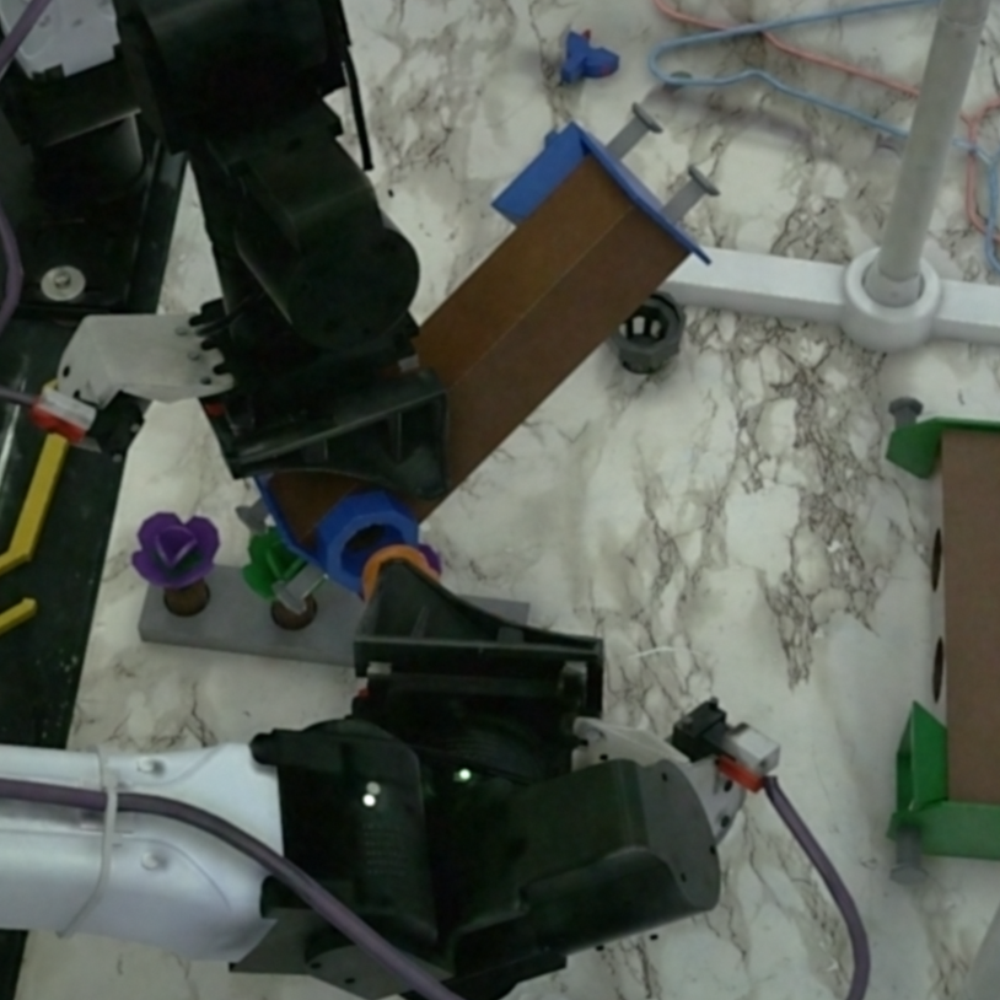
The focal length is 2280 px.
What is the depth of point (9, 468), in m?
1.278
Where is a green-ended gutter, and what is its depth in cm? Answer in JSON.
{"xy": [977, 691], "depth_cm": 115.2}
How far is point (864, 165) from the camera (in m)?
1.416
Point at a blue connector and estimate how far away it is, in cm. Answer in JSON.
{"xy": [585, 63], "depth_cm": 143.9}
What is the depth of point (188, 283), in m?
1.354
